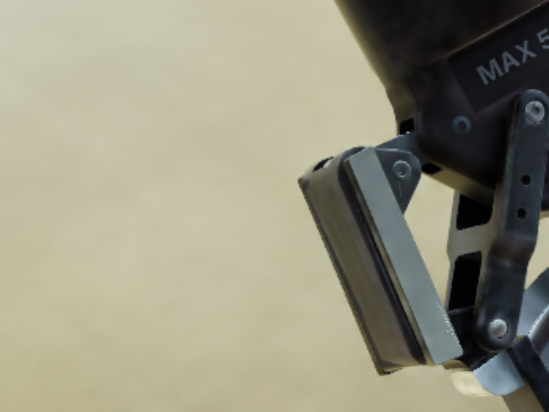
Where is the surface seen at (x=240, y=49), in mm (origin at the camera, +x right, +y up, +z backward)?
(-13, 61, -836)

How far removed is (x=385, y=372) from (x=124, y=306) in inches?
6.66

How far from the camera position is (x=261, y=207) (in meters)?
0.76

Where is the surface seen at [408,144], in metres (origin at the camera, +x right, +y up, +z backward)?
(0.036, 0.016, -0.574)

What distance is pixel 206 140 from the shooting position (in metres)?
0.79

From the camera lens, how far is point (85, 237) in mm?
760

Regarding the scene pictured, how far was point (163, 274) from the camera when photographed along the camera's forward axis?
73.7cm

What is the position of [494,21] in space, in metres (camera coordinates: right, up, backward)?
(0.057, 0.048, -0.557)

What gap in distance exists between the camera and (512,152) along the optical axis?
0.57m

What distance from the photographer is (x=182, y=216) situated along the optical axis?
76.0 centimetres

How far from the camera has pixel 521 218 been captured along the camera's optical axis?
57.0 centimetres

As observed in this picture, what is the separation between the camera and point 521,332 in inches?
23.89

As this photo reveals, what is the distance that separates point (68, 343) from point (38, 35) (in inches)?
7.44

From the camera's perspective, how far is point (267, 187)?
0.77 meters
